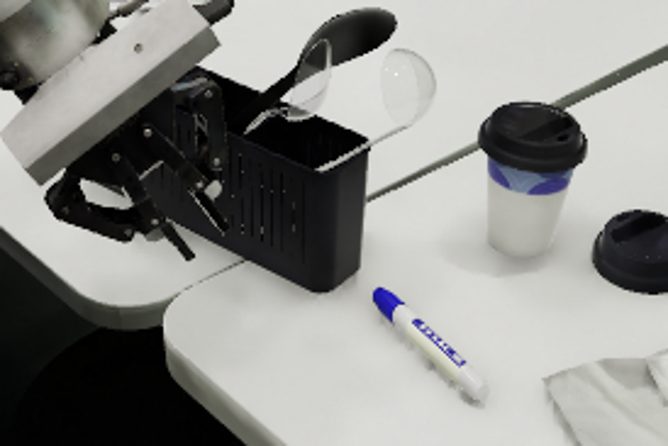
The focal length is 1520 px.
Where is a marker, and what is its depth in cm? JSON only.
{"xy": [464, 378], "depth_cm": 104.7}
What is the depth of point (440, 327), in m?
1.11
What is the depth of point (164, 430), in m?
2.07
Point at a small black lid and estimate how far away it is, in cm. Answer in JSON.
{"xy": [652, 261], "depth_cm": 113.6}
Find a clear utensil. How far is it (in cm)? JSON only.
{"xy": [310, 96], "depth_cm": 108.1}
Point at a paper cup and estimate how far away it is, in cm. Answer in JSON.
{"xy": [530, 227], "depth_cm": 115.8}
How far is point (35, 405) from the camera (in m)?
2.12
